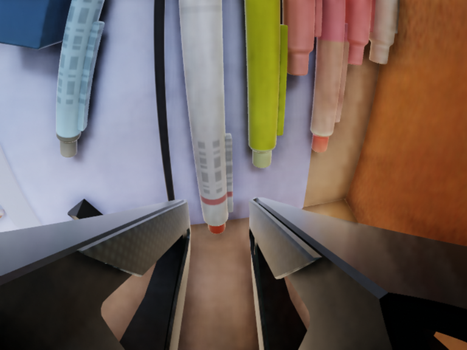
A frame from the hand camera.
Question: Distance between end-effector fingertips and the thin black rod (meters)? No need to be exact. Use a full sentence.
Answer: The distance from the fingertips to the thin black rod is 0.03 m.

Question: Do you know how far the fingertips are from the spot at pixel (157, 188) (meters)? No need to be exact. Use a full sentence.
Answer: From the end effector fingertips to the spot at pixel (157, 188) it is 0.03 m.

Question: lateral offset of the spot at pixel (363, 188) from the end effector's fingertips. Measure in meters. No need to be exact. Use a full sentence.
Answer: The side-to-side move that centers the gripper on the spot at pixel (363, 188) is 0.07 m to the right.

